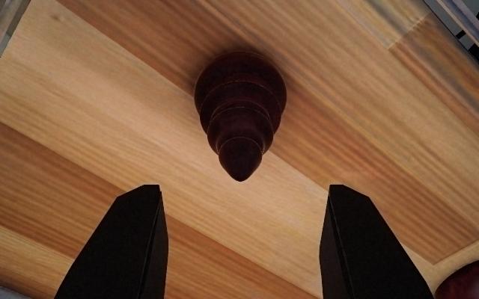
how wide would u say the dark red cone is
Give it in cm. Round it. Return JSON. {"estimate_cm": 3}
How far is the dark red cone from where the picture was taken in cm? Round it. Return JSON. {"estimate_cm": 13}
